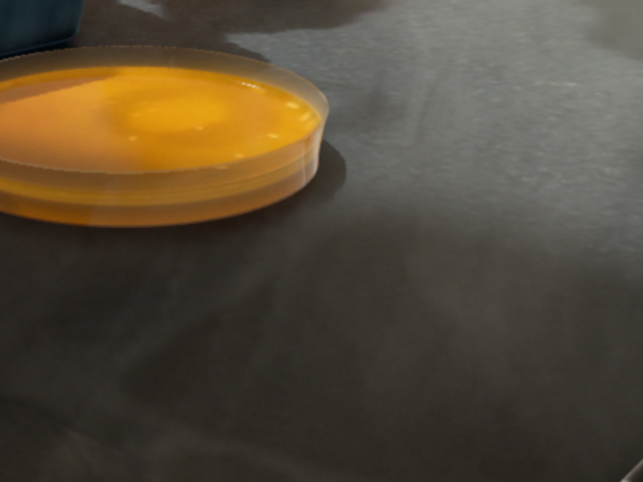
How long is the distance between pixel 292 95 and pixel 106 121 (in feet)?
0.187

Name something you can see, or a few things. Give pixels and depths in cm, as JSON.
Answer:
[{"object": "round dish", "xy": [55, 143], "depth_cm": 61.3}]

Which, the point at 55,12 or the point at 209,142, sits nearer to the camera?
the point at 209,142

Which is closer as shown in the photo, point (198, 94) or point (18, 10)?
point (198, 94)

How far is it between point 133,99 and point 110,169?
0.196ft

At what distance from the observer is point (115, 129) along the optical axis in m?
0.625

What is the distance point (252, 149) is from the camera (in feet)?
2.009

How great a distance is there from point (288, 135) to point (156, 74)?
0.221 ft

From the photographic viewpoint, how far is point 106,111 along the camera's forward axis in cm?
63.9

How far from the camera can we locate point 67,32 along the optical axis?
0.727 metres

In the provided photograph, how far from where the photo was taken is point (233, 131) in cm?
62.6

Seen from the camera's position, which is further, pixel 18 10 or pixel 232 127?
pixel 18 10

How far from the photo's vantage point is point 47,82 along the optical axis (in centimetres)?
66.3

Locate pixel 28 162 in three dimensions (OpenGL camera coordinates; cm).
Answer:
(-7.9, 2.1, -59.8)

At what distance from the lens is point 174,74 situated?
0.672 m

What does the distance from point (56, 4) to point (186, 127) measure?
11.2 cm

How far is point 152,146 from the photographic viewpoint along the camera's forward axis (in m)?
0.612

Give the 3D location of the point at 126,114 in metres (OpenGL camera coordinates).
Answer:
(-0.056, 0.037, -0.638)
